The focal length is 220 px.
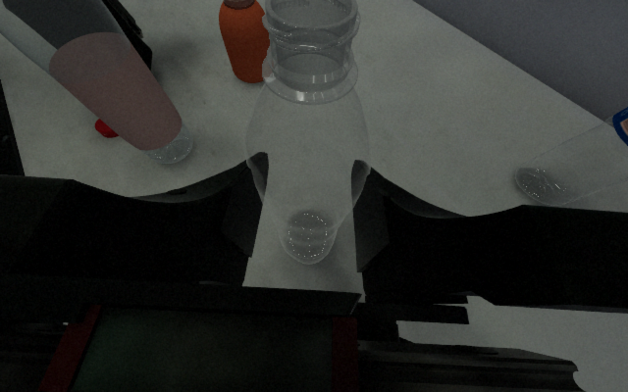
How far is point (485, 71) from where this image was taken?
1.260 ft

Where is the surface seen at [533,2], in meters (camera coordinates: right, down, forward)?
(0.349, -0.308, 0.357)

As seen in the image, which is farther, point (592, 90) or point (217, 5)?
point (217, 5)

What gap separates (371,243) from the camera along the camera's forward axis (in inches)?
3.69

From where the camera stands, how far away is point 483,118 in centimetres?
33.7

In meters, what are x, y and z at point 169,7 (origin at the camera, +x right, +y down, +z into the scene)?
(-0.275, -0.358, 0.425)

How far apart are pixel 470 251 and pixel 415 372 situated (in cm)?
2.4

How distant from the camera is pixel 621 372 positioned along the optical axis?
0.208m

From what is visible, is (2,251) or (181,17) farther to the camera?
(181,17)

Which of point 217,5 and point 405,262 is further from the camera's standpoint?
point 217,5

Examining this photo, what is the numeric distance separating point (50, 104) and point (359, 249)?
0.467 meters

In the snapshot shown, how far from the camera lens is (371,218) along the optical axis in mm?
95

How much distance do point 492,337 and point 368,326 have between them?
241 mm

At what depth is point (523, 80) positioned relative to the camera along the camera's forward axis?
377 mm

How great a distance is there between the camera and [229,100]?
331 millimetres

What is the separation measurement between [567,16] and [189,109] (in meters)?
0.577

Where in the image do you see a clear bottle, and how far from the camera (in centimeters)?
[325,168], 8.6 centimeters

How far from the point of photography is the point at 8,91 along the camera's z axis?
32.1 cm
